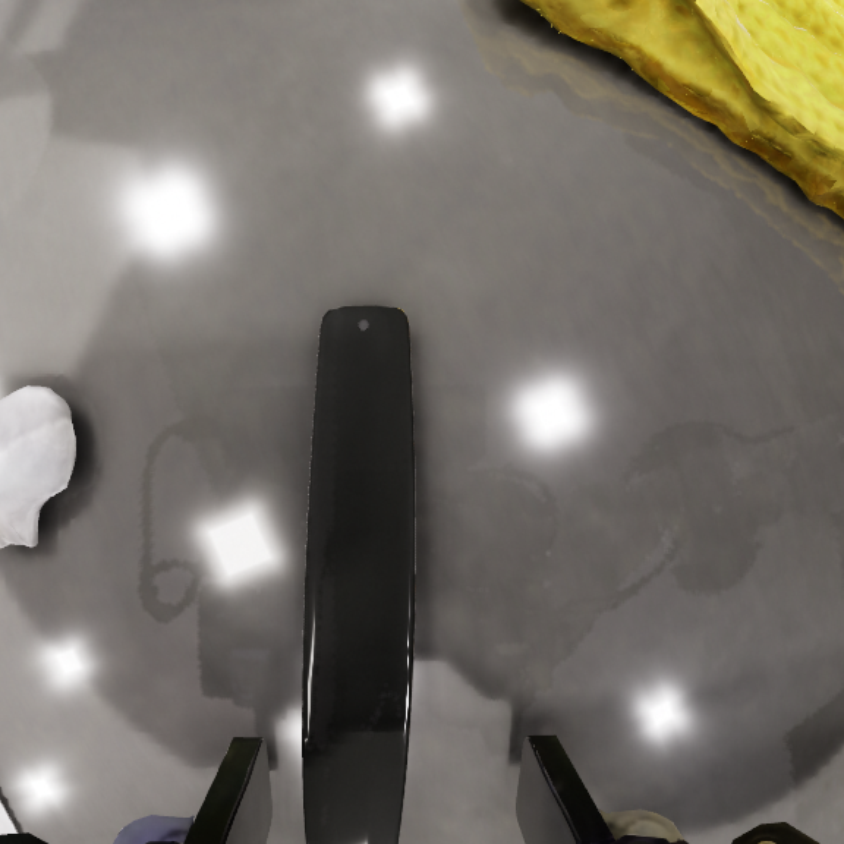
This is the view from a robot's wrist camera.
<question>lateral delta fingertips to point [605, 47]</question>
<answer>right by 52 millimeters</answer>
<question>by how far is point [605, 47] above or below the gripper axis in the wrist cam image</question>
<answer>up by 165 millimeters</answer>
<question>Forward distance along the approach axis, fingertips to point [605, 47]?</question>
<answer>about 8 millimeters</answer>
